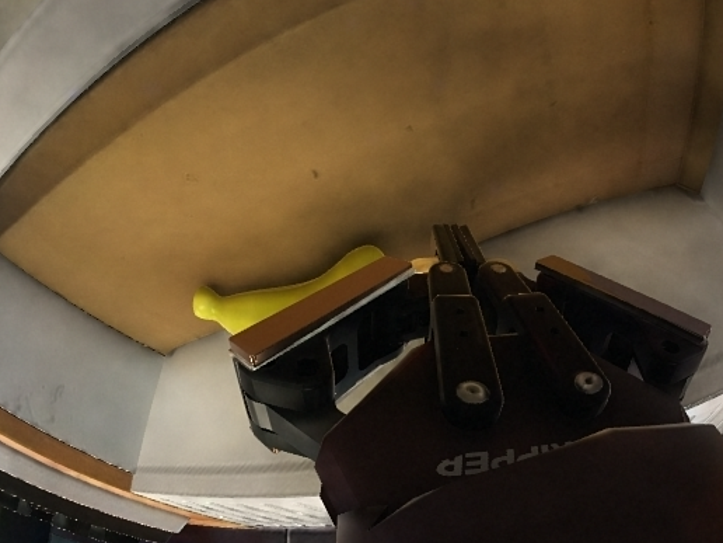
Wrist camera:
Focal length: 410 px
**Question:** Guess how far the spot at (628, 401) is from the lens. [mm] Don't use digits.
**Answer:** Seventy-five millimetres

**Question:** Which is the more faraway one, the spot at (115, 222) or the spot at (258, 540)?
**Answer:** The spot at (258, 540)

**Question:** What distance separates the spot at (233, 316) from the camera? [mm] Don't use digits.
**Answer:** One hundred eighty-five millimetres

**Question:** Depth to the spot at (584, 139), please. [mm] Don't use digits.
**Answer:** One hundred forty millimetres

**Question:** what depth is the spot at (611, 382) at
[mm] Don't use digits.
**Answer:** Eighty-one millimetres

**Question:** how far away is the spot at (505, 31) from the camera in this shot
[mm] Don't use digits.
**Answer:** One hundred one millimetres

